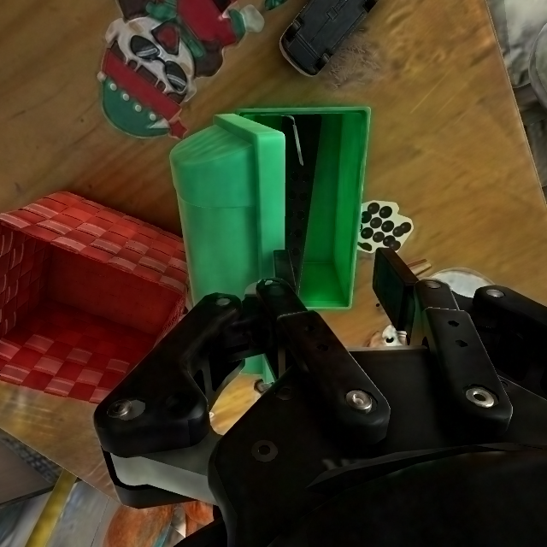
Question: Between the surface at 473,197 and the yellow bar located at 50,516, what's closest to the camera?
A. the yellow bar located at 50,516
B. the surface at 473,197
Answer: B

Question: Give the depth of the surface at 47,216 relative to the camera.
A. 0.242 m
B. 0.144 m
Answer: A

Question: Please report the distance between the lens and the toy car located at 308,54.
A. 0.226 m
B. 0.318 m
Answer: A

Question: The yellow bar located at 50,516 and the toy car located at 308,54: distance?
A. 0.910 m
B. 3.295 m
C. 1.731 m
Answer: C

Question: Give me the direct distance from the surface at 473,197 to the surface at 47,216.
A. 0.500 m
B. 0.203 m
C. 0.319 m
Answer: C

